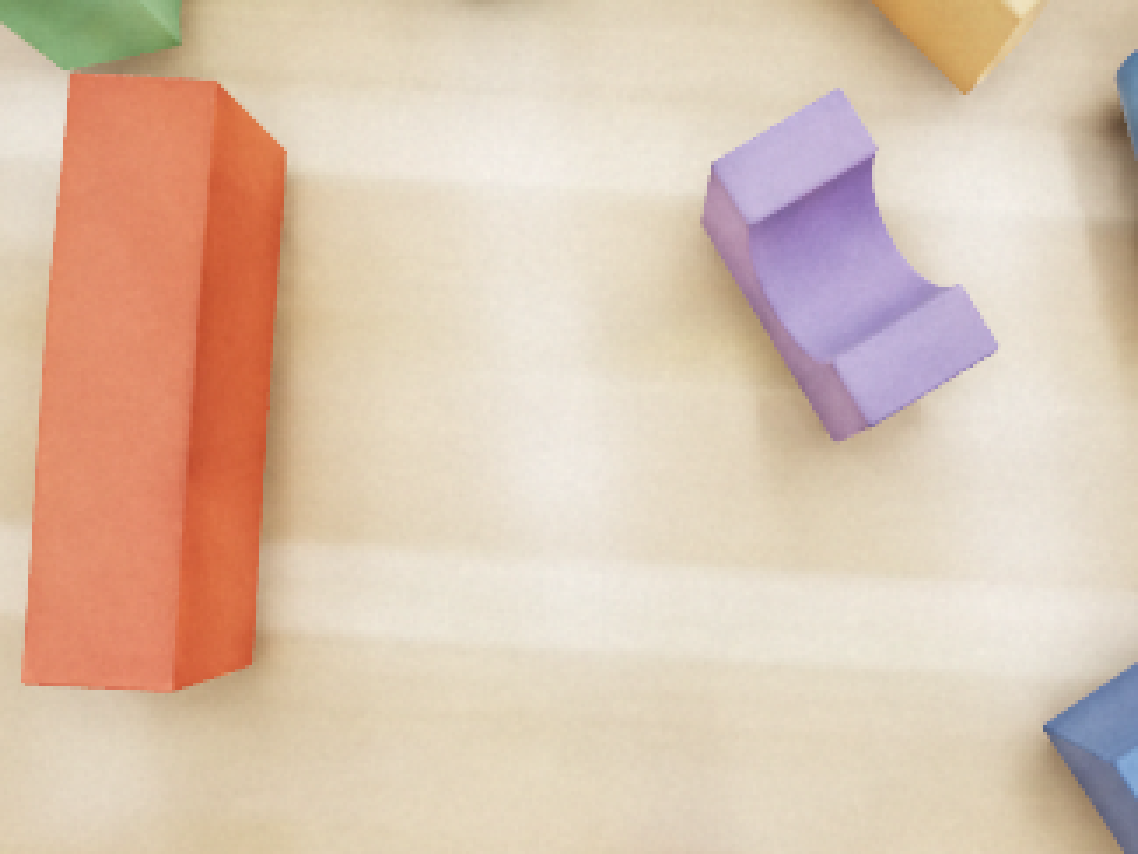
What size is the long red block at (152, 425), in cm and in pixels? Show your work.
True size ≈ 14.8 cm
Opposite edges: (135, 688), (176, 77)
Size in pixels = sqrt((176 - 135)^2 + (688 - 77)^2) = 612 px
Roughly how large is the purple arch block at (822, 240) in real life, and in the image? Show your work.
True size ≈ 7.5 cm
Opposite edges: (757, 133), (919, 398)
Size in pixels = sqrt((919 - 757)^2 + (398 - 133)^2) = 311 px
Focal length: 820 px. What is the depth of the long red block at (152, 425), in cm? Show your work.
Depth = focal length * true size / size in pixels = 820 * 14.8 / 612 = 19.8 cm
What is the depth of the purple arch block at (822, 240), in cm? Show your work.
Depth = focal length * true size / size in pixels = 820 * 7.5 / 311 = 19.8 cm
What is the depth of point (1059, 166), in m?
0.24
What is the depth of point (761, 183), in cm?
19.7
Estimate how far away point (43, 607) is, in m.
0.19
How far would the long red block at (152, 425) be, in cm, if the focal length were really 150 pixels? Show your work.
Depth = focal length * true size / size in pixels = 150 * 14.8 / 612 = 3.6 cm
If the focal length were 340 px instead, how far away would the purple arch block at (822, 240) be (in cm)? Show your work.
Depth = focal length * true size / size in pixels = 340 * 7.5 / 311 = 8.2 cm
